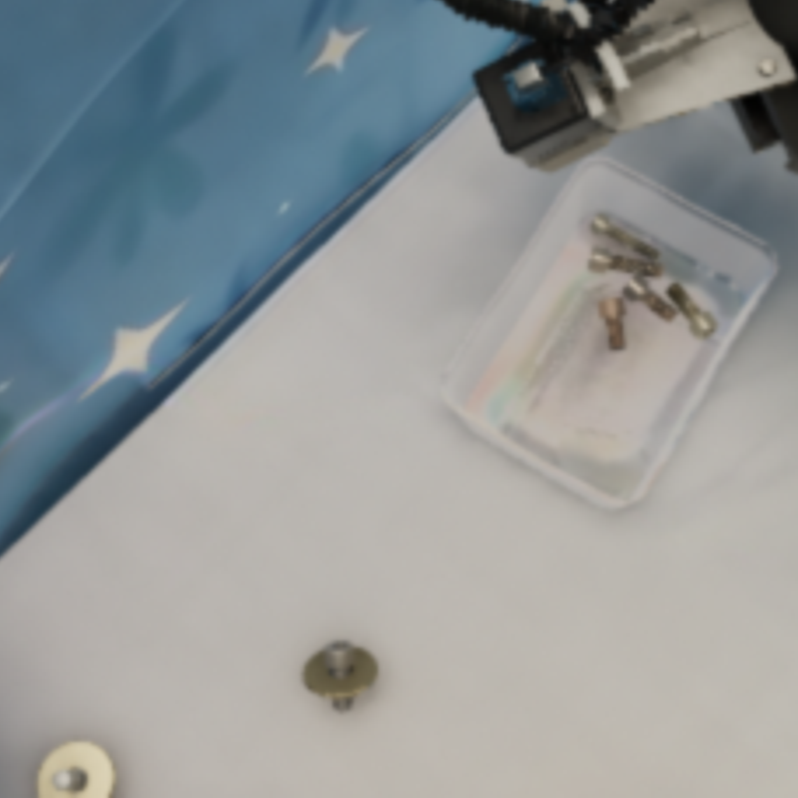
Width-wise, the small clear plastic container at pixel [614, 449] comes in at 4.0 inches.
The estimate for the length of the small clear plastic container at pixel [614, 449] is 5.7 inches.
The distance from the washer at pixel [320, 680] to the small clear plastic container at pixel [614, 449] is 6.6 inches.
